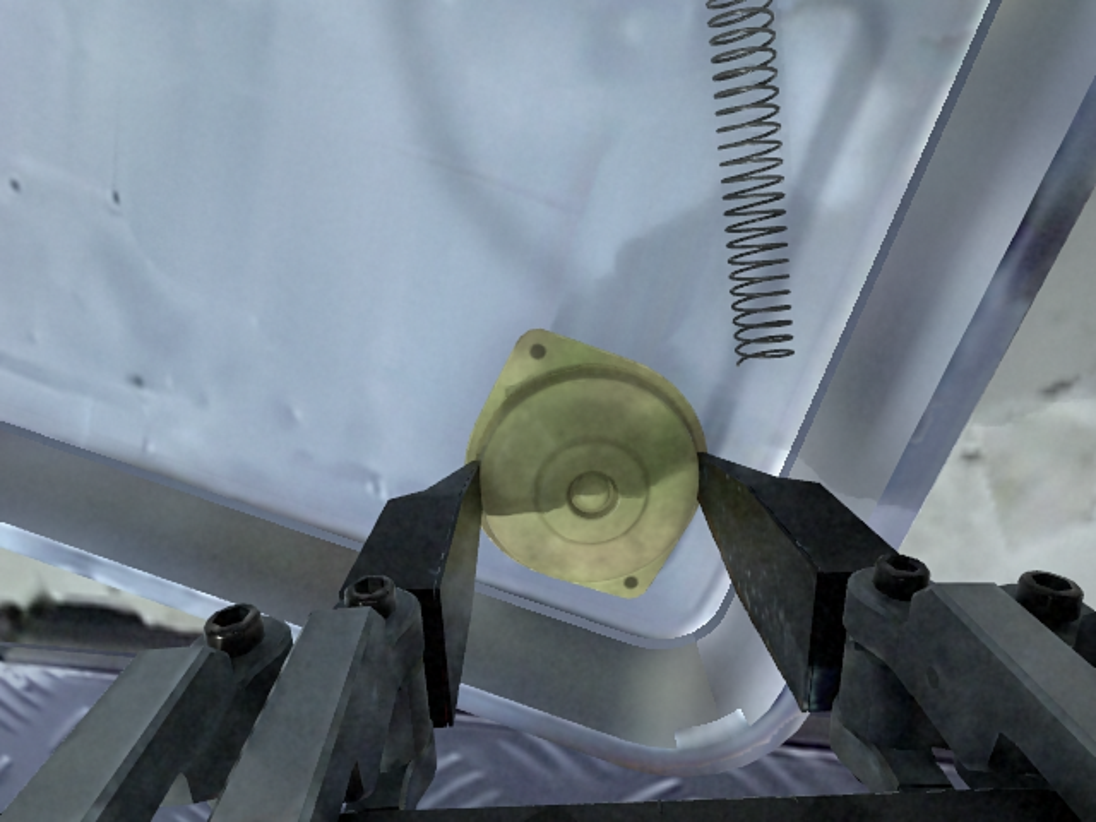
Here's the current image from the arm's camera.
Input: I'm curious how wide the round brass-colored component at pixel (x=625, y=456) is.
Output: ~4.9 cm.
Input: Work out how far the round brass-colored component at pixel (x=625, y=456) is from the camera's viewpoint.
Output: ~11.9 cm.
Input: The grey coil spring at pixel (x=776, y=177) to the round brass-colored component at pixel (x=625, y=456), how far?
Output: ~6.0 cm.
